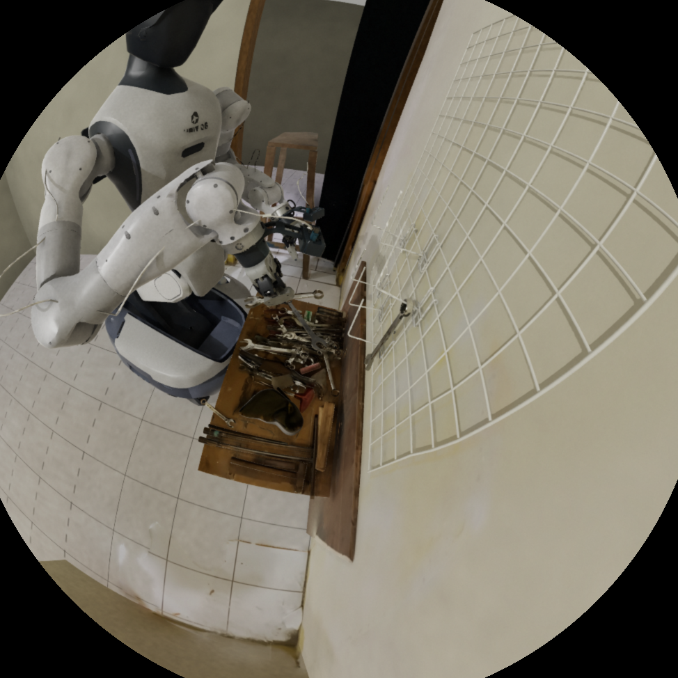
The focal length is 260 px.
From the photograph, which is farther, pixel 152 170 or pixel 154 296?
pixel 154 296

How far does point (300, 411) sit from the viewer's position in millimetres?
712

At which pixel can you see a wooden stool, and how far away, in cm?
(305, 138), 116.1 cm

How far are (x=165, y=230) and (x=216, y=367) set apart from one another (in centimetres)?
72.4

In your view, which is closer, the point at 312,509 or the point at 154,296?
the point at 154,296

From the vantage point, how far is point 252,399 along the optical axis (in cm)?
69.5

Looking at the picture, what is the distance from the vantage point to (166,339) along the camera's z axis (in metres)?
0.813

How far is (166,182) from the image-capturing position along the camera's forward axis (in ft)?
1.262

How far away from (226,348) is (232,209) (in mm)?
823

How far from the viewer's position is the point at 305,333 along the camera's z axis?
2.867 feet

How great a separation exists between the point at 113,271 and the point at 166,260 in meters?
0.079

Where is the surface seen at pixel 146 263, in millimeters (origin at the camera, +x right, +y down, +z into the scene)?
(-254, -100, 261)

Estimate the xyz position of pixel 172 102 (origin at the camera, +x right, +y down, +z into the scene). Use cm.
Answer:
(-32.3, -46.5, 26.7)

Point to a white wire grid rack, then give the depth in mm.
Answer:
(610, 338), 97 mm

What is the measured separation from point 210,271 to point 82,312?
19.51 inches

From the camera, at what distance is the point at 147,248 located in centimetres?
25.0

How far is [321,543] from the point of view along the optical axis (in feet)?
2.016

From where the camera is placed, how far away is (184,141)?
337mm

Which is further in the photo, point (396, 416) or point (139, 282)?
point (396, 416)
